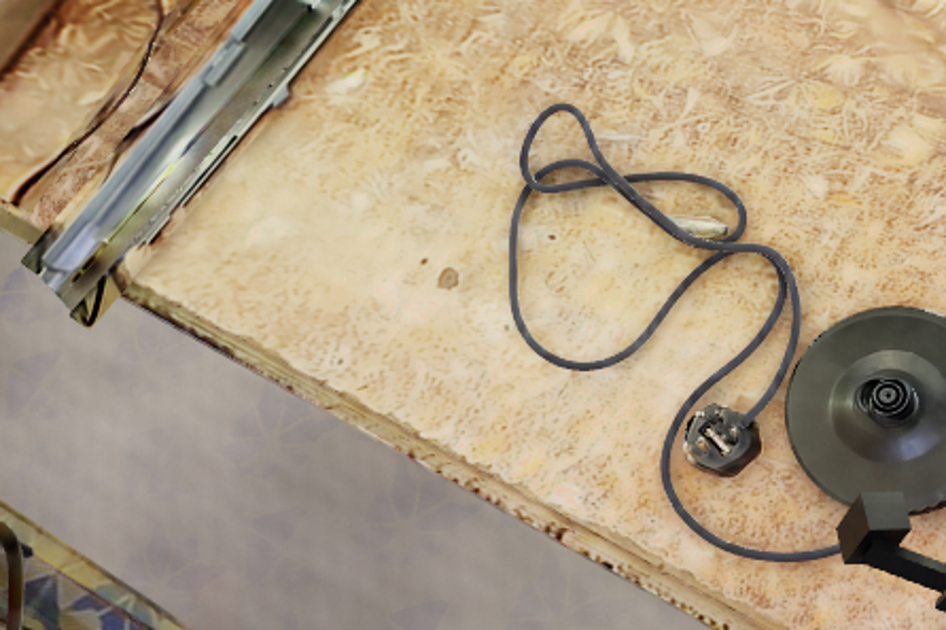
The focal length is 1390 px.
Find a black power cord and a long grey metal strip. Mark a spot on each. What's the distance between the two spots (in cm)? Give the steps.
Black power cord: pixel (713, 446), depth: about 99.2 cm
Long grey metal strip: pixel (117, 219), depth: about 120.8 cm
Gap in the image plane: about 54.0 cm
Depth gap = 120.8 - 99.2 = 21.6 cm
Straight-line distance = sqrt(gap in the image plane^2 + depth gap^2) = sqrt(54.0^2 + 21.6^2) = 58.2 cm
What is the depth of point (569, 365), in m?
1.017
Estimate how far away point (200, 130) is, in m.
1.231
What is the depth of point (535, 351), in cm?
102.7
